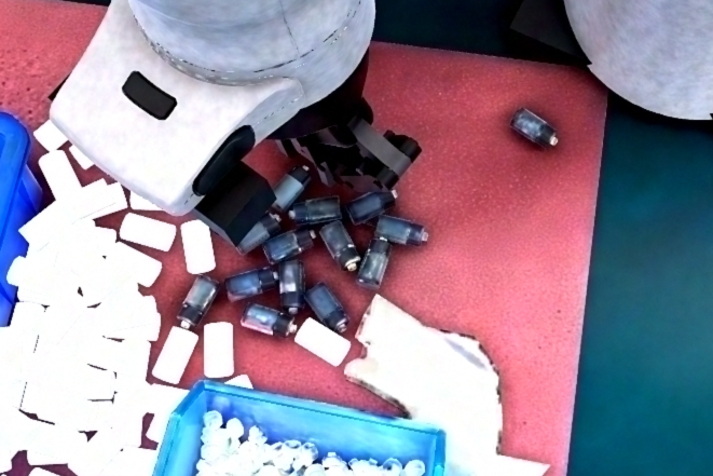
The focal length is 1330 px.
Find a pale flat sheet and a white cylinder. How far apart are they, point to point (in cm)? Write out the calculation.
Pale flat sheet: pixel (397, 341), depth ≈ 66.3 cm
White cylinder: pixel (129, 226), depth ≈ 66.6 cm
Offset in the image plane ≈ 14.6 cm
Depth offset = 66.6 − 66.3 = 0.3 cm
Distance = √(offset in the image plane² + depth offset²) = √(14.6² + 0.3²) = 14.6 cm
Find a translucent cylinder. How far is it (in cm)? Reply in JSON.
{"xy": [200, 295], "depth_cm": 65.7}
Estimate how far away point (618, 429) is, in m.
0.659
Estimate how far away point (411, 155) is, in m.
0.598
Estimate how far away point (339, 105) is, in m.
0.557
